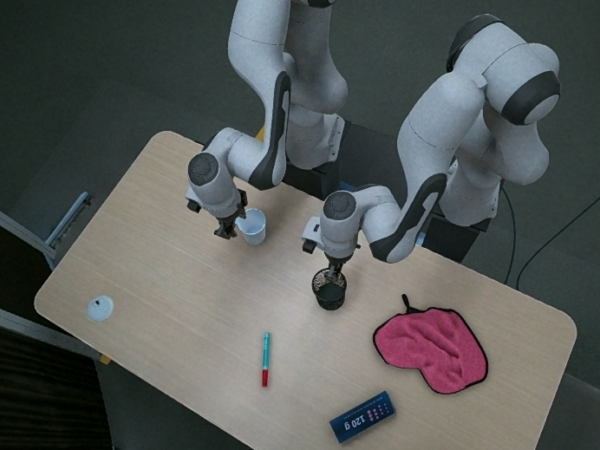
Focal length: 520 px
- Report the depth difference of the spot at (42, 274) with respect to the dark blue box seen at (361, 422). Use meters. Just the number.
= 0.68
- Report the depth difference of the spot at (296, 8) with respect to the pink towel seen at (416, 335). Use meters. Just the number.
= -0.24
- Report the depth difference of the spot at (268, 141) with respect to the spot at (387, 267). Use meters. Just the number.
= -0.39
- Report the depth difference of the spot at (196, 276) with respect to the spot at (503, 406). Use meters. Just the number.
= 0.21
